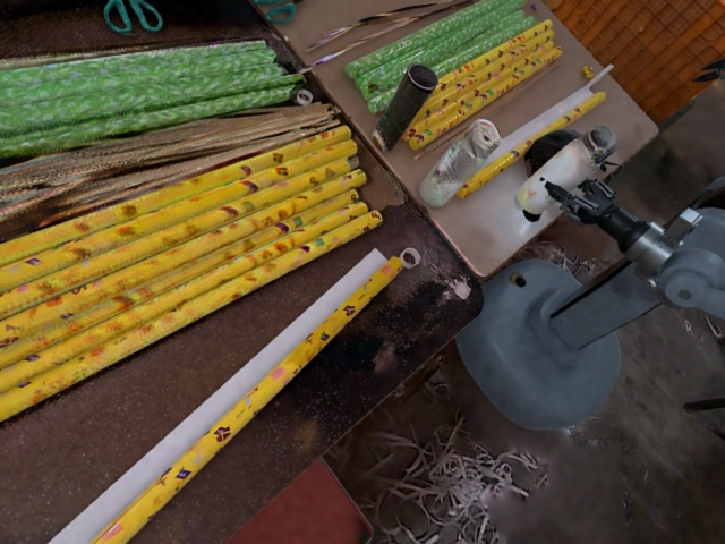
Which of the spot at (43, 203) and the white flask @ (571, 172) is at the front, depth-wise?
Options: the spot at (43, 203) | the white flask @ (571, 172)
the spot at (43, 203)
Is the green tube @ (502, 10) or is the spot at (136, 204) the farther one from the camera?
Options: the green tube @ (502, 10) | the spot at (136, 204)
the green tube @ (502, 10)
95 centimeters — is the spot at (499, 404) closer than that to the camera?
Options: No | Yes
No
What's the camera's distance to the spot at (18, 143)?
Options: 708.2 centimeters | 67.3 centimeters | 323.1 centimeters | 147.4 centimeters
67.3 centimeters
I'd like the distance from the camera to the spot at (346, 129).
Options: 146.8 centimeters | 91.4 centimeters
91.4 centimeters
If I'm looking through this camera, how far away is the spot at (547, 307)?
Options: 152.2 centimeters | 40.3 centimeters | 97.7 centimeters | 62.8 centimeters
152.2 centimeters
